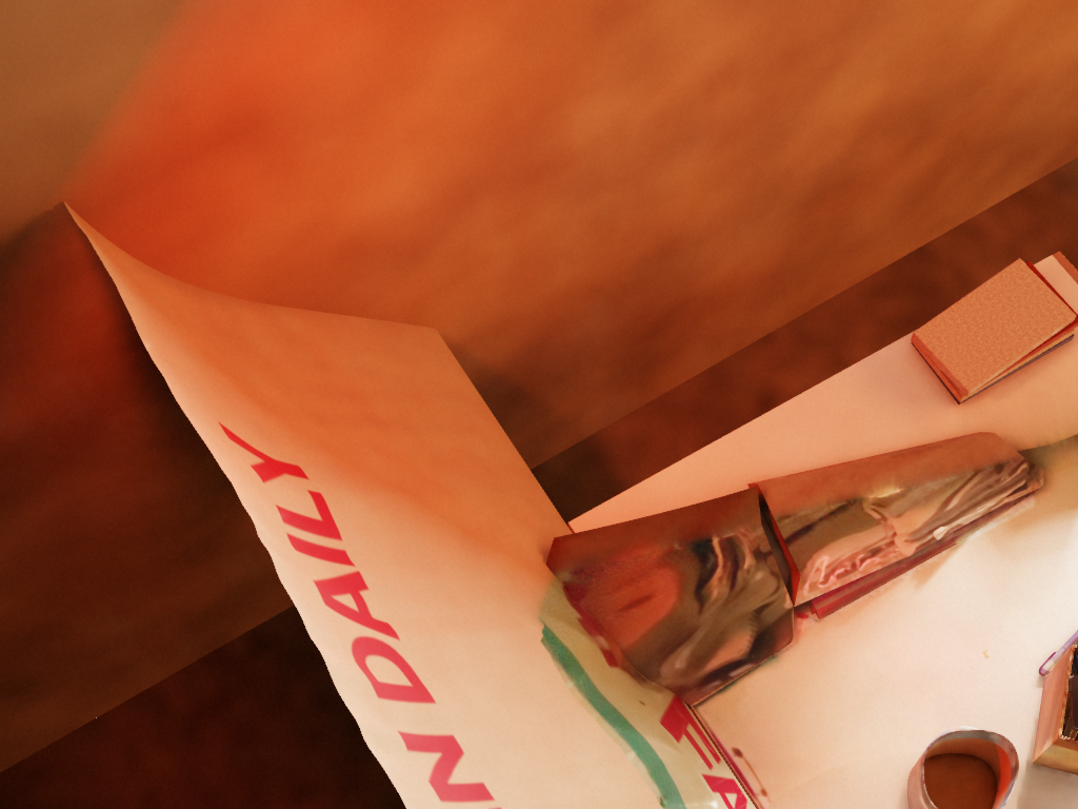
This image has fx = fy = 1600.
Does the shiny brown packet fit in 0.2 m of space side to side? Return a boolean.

false

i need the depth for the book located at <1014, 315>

2.39 m

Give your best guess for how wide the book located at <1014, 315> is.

0.13 m

